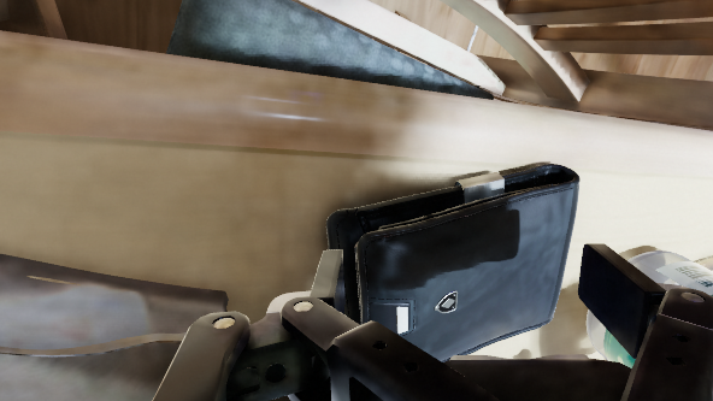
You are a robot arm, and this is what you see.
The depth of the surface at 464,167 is 18.6cm.
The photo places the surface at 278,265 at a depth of 17.6cm.
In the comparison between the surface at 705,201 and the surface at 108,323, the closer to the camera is the surface at 108,323.
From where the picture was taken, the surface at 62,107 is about 12.8cm away.
